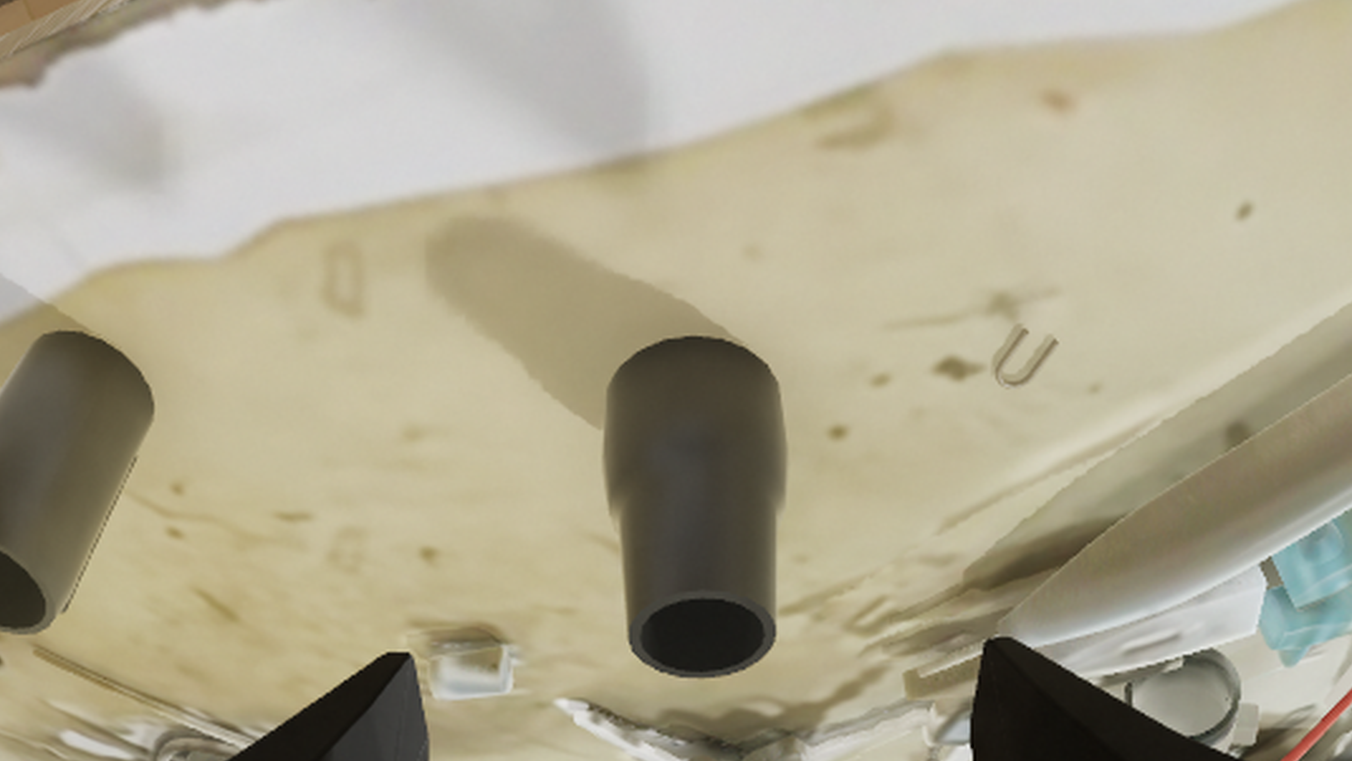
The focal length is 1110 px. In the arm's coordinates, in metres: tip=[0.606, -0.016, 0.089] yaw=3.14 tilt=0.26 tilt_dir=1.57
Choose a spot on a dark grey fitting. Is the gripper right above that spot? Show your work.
Dark grey fitting: at (706, 471)
Where the gripper would land: (696, 595)
Error right in the image ≈ 0.002 m
Error up in the image ≈ 0.003 m
Image right, in the arm's axes = (cos(yaw), sin(yaw)) = (cos(3.14), sin(3.14)) = (-1.000, 0.002)
Image up, in the arm's axes = (-sin(yaw), cos(yaw)) = (-0.002, -1.000)
Move = error right * image right + error up * image up = 0.002 * (-1.000, 0.002) + 0.003 * (-0.002, -1.000) = (-0.002, -0.003) m
Target = tip + move = (0.606, -0.016) + (-0.002, -0.003) = (0.604, -0.019) m
Length of the move = sqrt((-0.002)^2 + (-0.003)^2) = 0.004 m
Lined up (within 0.02 m)? 0.004 < 0.02, so yes
